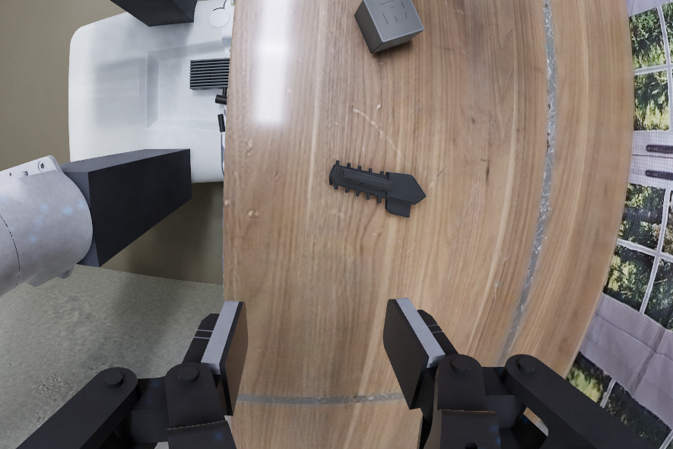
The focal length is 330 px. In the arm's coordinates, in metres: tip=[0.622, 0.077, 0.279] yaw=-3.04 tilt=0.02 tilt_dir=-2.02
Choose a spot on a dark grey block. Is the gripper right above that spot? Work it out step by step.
Dark grey block: pixel (395, 7)
Going straight down, the gripper lands at: (298, 187)
Error right in the picture ≈ 0.102 m
Error up in the picture ≈ 0.204 m
Picture right, in the arm's axes = (cos(yaw), sin(yaw)) = (cos(-3.04), sin(-3.04)) = (-0.995, -0.101)
Picture up, in the arm's axes = (-sin(yaw), cos(yaw)) = (0.101, -0.995)
Move = error right × picture right + error up × picture up = 0.102 × (-0.995, -0.101) + 0.204 × (0.101, -0.995) = (-0.081, -0.213) m
Goal = tip + move = (0.622, 0.077) + (-0.081, -0.213) = (0.541, -0.136) m
Length of the move = √((-0.081)² + (-0.213)²) = 0.228 m
Lined up (within 0.02 m)? 0.228 ≥ 0.02, so no
